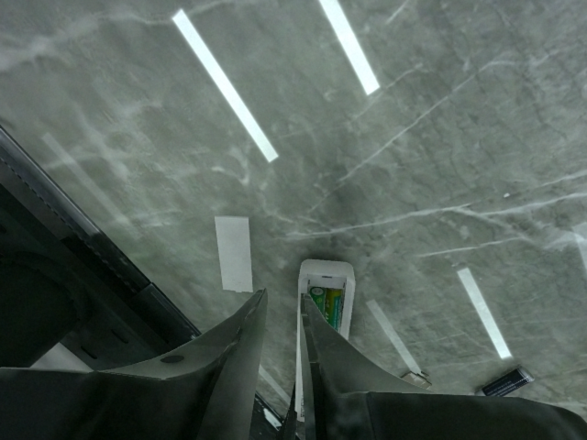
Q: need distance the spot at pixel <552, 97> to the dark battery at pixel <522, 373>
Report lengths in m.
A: approx. 0.186 m
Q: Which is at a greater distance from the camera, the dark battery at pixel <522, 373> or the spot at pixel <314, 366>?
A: the dark battery at pixel <522, 373>
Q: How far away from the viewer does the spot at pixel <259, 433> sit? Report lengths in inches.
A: approx. 10.5 in
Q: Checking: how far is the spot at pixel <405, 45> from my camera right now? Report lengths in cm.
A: approx. 12.4 cm
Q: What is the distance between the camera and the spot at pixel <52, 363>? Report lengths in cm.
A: approx. 26.0 cm
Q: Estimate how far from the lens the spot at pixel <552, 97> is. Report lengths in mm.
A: approx. 124 mm
